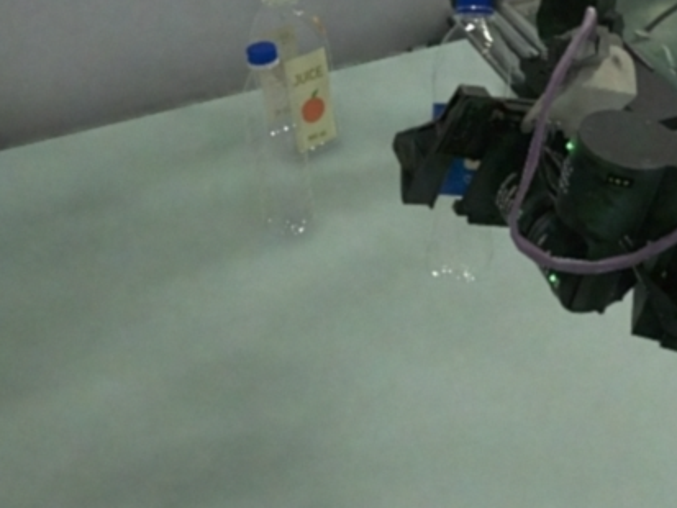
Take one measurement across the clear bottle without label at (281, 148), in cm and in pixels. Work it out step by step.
Actual size ~ 5.9 cm
Edge pixels: (249, 154), (306, 144)
Size in pixels = sqrt((306 - 249)**2 + (154 - 144)**2) = 58 px
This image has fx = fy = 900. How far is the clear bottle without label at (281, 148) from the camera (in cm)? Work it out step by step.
Depth = focal length * actual size / size in pixels = 900 * 5.9 / 58 = 91.6 cm
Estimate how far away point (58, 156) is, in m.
1.176
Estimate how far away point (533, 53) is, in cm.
123.2
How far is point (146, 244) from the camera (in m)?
1.007
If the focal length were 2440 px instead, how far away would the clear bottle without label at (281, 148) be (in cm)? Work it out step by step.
Depth = focal length * actual size / size in pixels = 2440 * 5.9 / 58 = 248.2 cm
